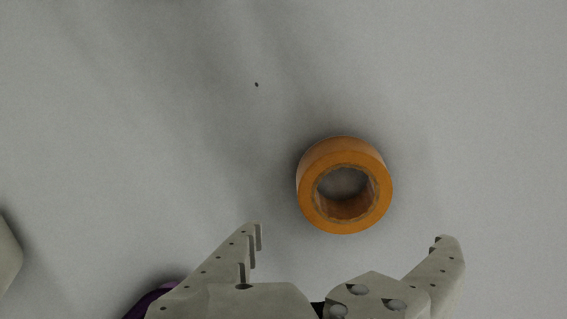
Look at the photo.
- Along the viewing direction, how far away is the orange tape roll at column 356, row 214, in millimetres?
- 232 mm.
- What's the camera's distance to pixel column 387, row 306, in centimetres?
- 12 cm.
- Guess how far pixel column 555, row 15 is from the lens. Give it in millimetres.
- 213 mm.
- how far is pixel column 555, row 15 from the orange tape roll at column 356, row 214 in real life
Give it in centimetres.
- 12 cm.
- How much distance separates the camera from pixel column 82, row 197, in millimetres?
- 244 mm.
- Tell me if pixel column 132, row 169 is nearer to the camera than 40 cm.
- Yes.
